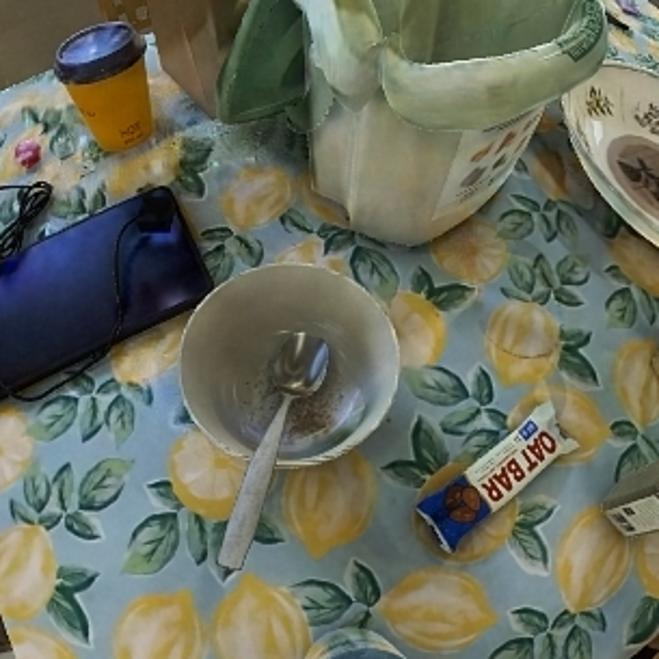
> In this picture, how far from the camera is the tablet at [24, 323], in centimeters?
39.4
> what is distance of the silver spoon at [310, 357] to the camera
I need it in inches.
15.3
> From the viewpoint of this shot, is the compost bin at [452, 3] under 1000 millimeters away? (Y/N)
Y
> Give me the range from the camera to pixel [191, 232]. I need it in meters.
0.453
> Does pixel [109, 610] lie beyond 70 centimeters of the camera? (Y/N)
N
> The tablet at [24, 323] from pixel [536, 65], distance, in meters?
0.444
